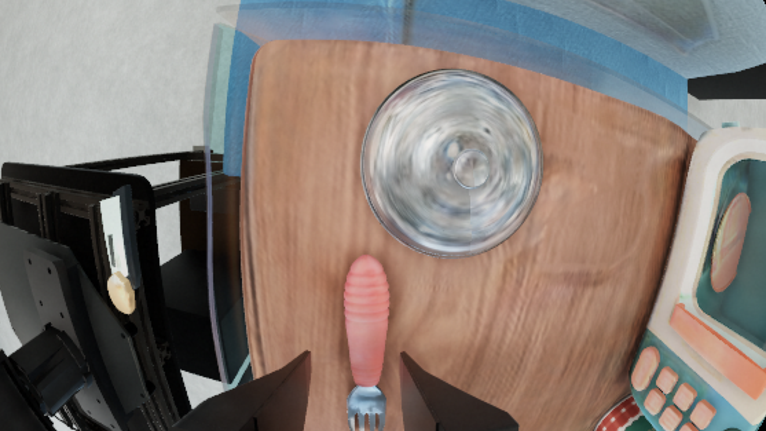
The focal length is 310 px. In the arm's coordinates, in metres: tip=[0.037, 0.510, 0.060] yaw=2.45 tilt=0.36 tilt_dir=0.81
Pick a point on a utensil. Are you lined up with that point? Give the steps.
Utensil: at (370, 347)
Where the gripper would land: (356, 348)
Error right in the image ≈ 0.007 m
Error up in the image ≈ 0.001 m
Image right, in the arm's axes = (cos(yaw), sin(yaw)) = (cos(2.45), sin(2.45)) = (-0.770, 0.638)
Image up, in the arm's axes = (-sin(yaw), cos(yaw)) = (-0.638, -0.770)
Move = error right * image right + error up * image up = 0.007 * (-0.770, 0.638) + 0.001 * (-0.638, -0.770) = (-0.006, 0.004) m
Goal = tip + move = (0.037, 0.510) + (-0.006, 0.004) = (0.031, 0.514) m
Distance to move = sqrt((-0.006)^2 + 0.004^2) = 0.007 m
Lined up (within 0.02 m)? 0.007 < 0.02, so yes
